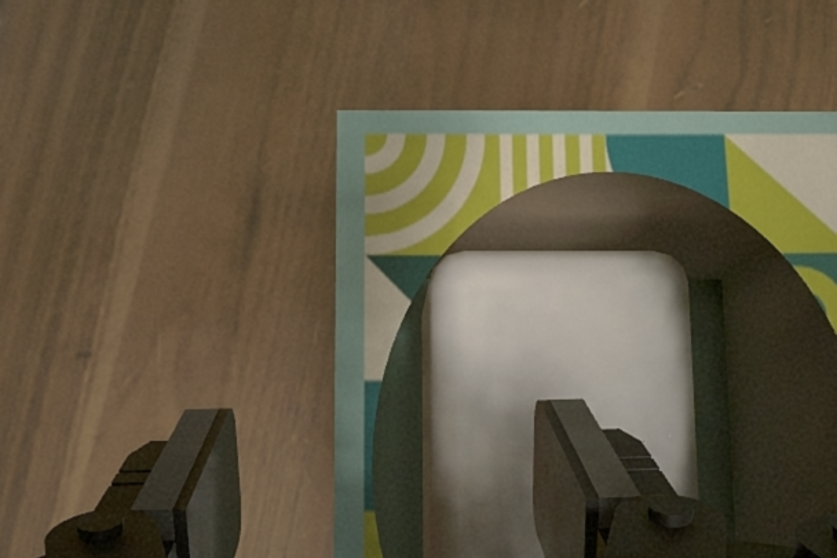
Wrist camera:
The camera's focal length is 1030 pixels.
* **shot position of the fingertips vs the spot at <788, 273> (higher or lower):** lower
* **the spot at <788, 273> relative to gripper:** 10.0 cm to the right, 0.7 cm up, 10.2 cm forward
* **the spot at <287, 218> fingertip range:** 24.4 cm
